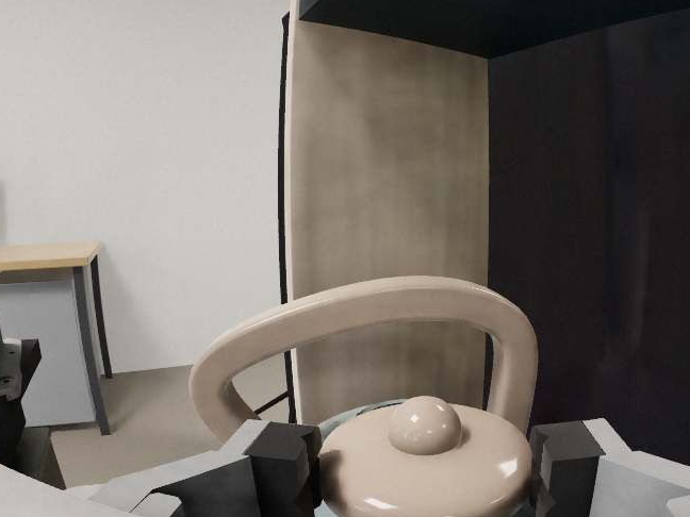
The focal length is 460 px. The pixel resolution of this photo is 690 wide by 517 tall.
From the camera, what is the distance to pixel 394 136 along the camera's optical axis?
8.83 inches

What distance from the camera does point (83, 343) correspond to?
1.64m

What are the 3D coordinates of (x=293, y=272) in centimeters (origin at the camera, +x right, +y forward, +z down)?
(-2.4, 21.0, 0.7)

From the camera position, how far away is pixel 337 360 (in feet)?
0.74

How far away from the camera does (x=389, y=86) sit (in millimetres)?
219

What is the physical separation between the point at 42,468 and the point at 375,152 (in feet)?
1.22

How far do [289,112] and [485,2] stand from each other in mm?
99

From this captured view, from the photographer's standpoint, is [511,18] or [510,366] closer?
[510,366]

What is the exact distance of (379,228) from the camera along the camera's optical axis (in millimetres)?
227

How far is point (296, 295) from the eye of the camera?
0.21 meters

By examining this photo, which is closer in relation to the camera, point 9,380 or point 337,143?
point 337,143

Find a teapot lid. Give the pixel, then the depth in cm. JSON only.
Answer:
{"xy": [425, 461], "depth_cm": 8.1}

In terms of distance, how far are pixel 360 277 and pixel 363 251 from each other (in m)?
0.01

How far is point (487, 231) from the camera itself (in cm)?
25.8

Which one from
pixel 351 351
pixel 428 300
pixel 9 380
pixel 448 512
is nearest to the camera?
pixel 448 512

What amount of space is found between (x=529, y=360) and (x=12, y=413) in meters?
0.38

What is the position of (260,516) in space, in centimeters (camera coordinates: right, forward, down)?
(-1.7, 7.4, 4.7)

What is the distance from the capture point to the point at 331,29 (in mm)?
202

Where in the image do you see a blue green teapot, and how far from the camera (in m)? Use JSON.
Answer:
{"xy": [358, 303], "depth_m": 0.134}
